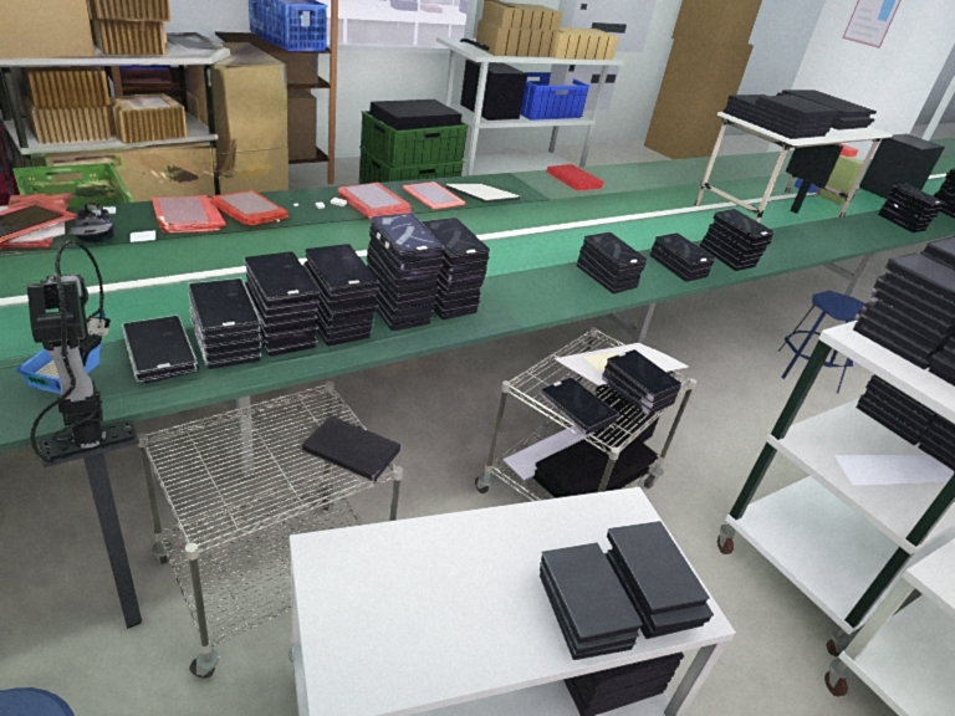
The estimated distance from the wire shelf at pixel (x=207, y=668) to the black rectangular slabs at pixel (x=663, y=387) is 1.69 metres.
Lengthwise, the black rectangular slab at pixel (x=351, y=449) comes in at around 0.25 metres.
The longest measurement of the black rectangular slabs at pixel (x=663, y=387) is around 0.29 metres.
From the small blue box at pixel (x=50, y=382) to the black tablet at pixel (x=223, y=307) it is 0.48 metres.
